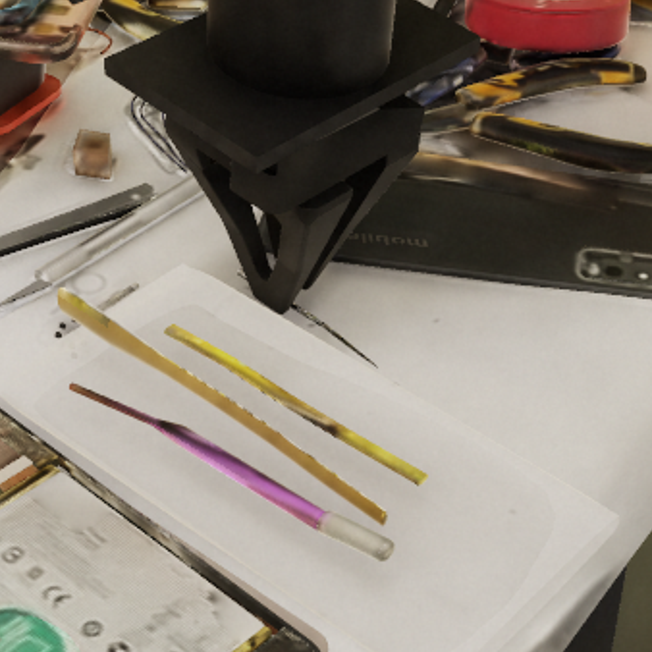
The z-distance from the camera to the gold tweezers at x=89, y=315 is 52 centimeters.
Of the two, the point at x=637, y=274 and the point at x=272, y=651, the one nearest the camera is the point at x=272, y=651.
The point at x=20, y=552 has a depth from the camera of 45 centimeters.
